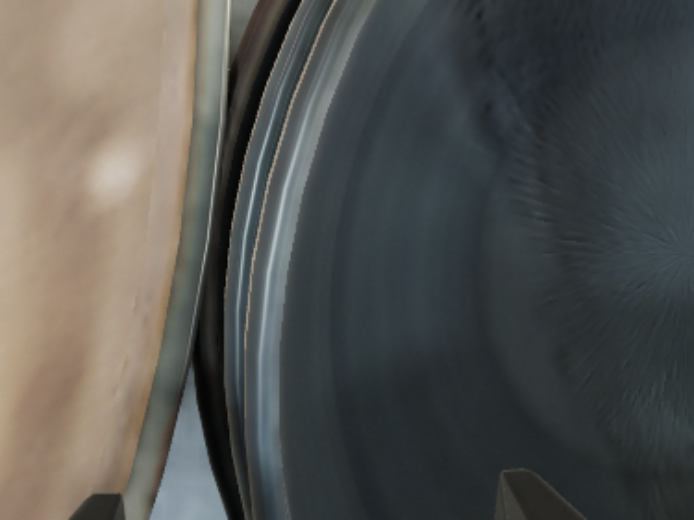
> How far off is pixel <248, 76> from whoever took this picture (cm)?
Around 15.2 cm.
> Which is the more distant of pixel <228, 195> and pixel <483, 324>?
Pixel <483, 324>.
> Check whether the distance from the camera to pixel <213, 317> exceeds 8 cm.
Yes.
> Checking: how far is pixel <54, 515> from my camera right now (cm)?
Around 15.1 cm.
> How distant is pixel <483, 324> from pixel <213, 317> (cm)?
Around 5.4 cm.
